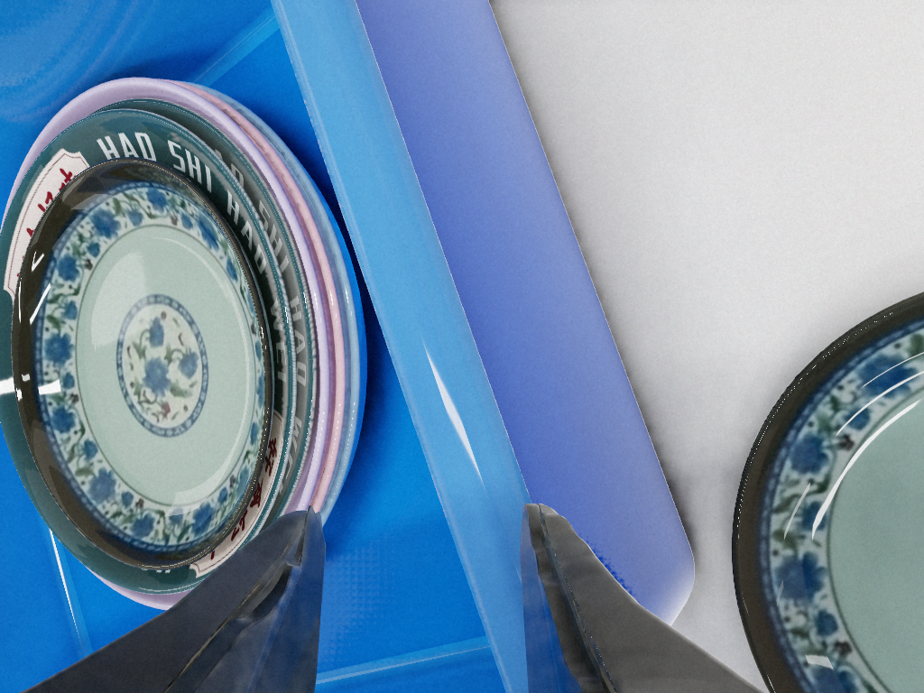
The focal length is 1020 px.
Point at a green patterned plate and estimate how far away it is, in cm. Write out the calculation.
Pixel: (179, 344)
Endpoints: (142, 158), (142, 569)
Size in the image = 569 - 158 = 411 px
Actual size ≈ 15.1 cm
Distance from the camera = focal length × actual size / size in the image = 1020 × 15.1 / 411 = 37.5 cm
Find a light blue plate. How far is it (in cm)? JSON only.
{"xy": [313, 195], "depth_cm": 33.9}
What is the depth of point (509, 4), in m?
0.327
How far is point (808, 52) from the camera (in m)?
0.273
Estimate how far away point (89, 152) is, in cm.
39.4
